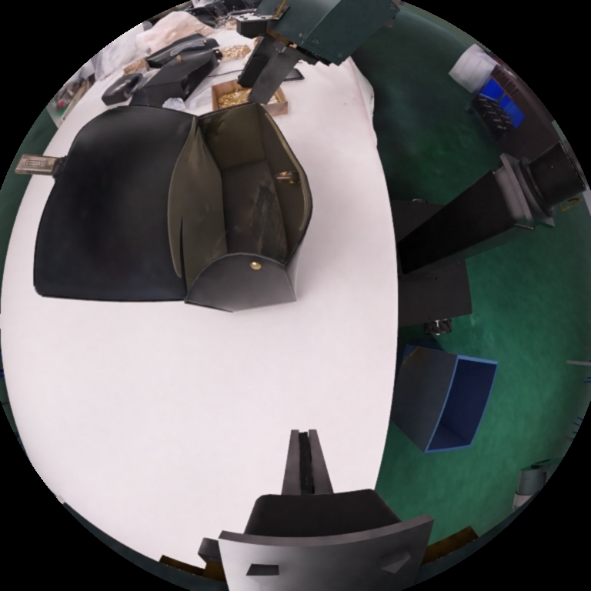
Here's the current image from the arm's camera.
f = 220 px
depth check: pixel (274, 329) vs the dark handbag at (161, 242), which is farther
Given pixel (274, 329) and the dark handbag at (161, 242), the farther one from the lens is pixel (274, 329).
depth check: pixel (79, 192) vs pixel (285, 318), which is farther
Given pixel (79, 192) and pixel (285, 318), the farther one from the lens is pixel (285, 318).
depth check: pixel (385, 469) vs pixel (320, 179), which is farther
Given pixel (385, 469) and pixel (320, 179), the farther one from the lens is pixel (385, 469).
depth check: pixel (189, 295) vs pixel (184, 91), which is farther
Given pixel (189, 295) and pixel (184, 91), the farther one from the lens is pixel (184, 91).
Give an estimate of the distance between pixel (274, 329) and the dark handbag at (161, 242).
The vector from pixel (274, 329) to the dark handbag at (161, 242) has a length of 184 millimetres.
